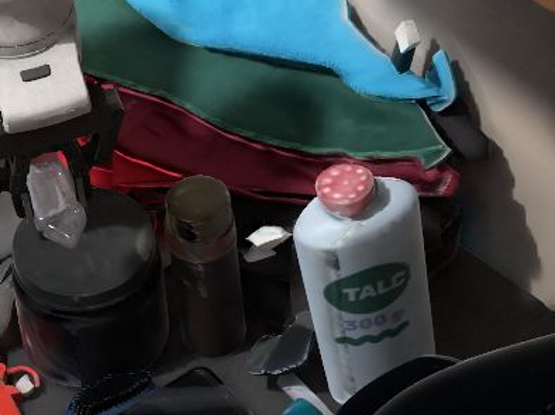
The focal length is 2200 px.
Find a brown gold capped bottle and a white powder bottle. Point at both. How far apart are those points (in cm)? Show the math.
Brown gold capped bottle: pixel (206, 275), depth ≈ 175.3 cm
White powder bottle: pixel (359, 301), depth ≈ 169.9 cm
Difference in the image plane ≈ 12.4 cm
Depth difference = 175.3 - 169.9 = 5.4 cm
Straight-line distance = sqrt(difference in the image plane^2 + depth difference^2) = sqrt(12.4^2 + 5.4^2) = 13.5 cm
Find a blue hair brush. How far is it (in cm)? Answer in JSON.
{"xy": [104, 398], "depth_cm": 177.8}
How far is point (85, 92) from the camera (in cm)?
156.4
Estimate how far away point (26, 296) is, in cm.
176.2
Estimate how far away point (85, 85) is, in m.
1.567
